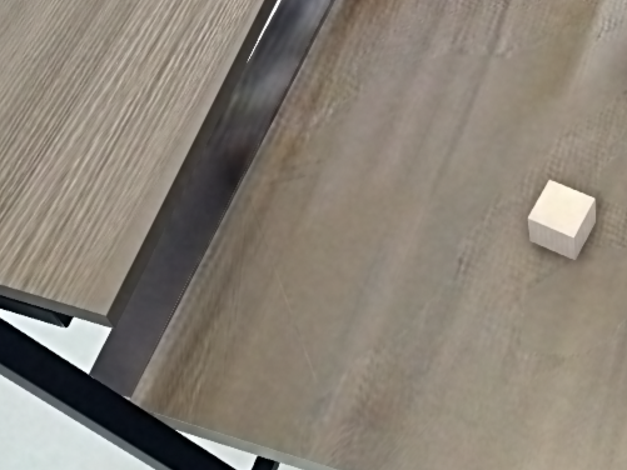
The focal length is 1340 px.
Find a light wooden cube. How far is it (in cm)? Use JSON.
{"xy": [561, 226], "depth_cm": 77.3}
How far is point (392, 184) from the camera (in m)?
0.830
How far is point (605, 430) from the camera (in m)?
0.729
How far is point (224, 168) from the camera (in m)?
0.843
